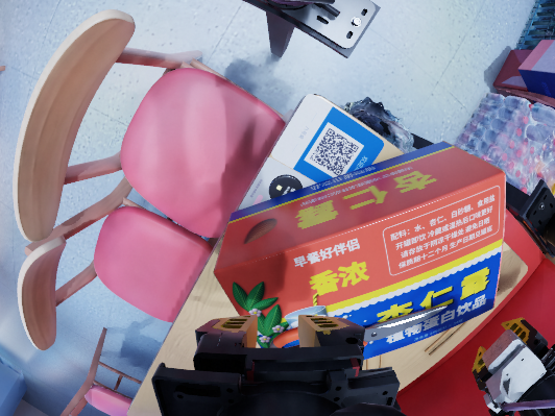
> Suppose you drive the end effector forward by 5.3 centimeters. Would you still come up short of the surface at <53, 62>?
yes
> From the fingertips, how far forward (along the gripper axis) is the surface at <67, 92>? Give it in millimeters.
~198 millimeters
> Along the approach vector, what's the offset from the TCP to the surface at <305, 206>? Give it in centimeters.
~15.1 centimeters
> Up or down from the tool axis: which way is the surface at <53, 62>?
up
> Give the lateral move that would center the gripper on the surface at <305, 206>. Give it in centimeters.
right 3.5 centimeters
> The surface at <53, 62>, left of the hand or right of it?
left
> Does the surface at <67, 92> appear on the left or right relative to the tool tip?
left
